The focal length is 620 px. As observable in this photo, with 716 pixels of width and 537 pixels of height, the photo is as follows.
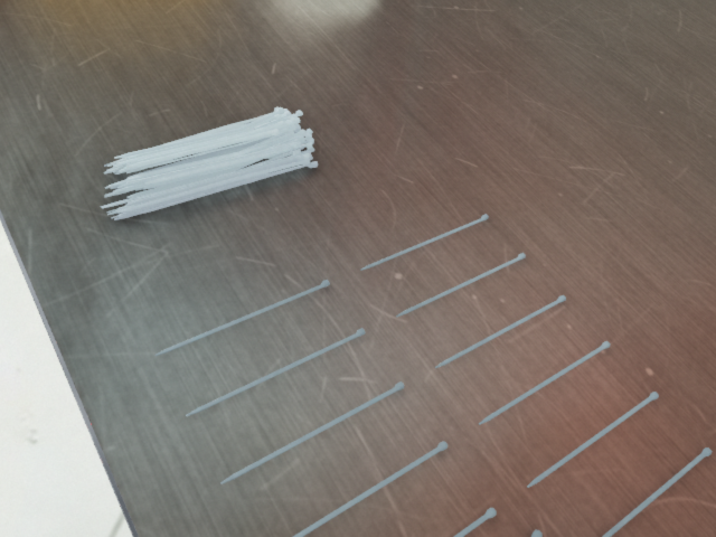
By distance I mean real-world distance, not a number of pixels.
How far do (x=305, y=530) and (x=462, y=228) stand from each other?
0.786 feet

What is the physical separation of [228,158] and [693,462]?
0.356 m

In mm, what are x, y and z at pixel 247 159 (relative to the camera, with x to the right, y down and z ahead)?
(-78, -77, 443)

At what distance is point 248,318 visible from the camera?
37.8 centimetres

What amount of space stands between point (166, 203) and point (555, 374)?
27.7cm

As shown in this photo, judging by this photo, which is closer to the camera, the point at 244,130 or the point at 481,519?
the point at 481,519

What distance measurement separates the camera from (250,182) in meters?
0.450

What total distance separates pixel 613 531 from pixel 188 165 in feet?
1.122

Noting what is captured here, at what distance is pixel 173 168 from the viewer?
42.2 cm

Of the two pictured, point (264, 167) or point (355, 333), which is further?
point (264, 167)

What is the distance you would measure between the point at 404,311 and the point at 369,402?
69 millimetres

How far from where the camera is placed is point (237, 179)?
43.9cm

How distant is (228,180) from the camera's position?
0.436 metres

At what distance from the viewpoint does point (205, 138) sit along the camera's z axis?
435 millimetres

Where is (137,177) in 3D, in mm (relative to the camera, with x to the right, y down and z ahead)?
(-145, -60, 411)

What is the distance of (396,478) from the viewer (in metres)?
0.329

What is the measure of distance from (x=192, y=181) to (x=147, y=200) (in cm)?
3.6

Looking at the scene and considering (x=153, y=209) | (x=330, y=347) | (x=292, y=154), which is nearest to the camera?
(x=330, y=347)

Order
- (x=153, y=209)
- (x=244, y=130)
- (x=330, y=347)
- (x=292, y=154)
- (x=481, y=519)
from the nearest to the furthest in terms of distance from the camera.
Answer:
(x=481, y=519)
(x=330, y=347)
(x=153, y=209)
(x=244, y=130)
(x=292, y=154)

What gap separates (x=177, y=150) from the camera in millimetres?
419

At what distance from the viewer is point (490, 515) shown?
32.2 centimetres

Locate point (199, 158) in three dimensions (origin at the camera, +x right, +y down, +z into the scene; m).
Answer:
(-0.112, -0.078, 0.444)

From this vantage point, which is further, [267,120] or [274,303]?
[267,120]
